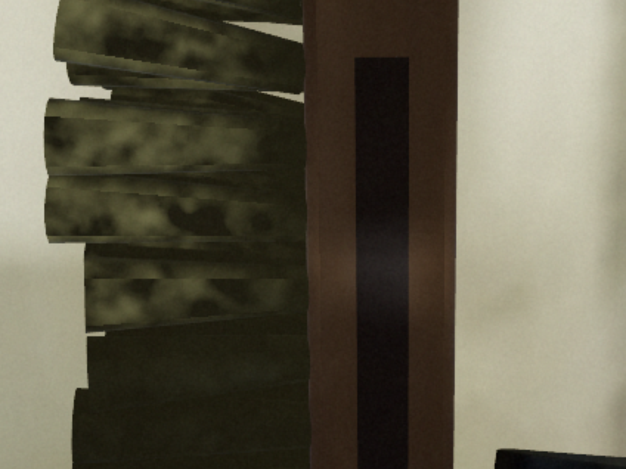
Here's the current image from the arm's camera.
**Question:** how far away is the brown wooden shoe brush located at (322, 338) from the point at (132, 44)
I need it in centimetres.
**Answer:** A straight line from the point at (132, 44) to the brown wooden shoe brush located at (322, 338) would be 3.3 cm long.

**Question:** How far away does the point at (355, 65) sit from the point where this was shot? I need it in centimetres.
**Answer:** The range from the camera to the point at (355, 65) is 9.5 cm.

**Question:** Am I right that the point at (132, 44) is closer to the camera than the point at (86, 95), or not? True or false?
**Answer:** true

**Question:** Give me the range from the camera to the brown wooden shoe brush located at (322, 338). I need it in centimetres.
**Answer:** The camera depth at the brown wooden shoe brush located at (322, 338) is 10.1 cm.

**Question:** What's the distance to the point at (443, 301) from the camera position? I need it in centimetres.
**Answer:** The distance from the camera to the point at (443, 301) is 10.0 cm.

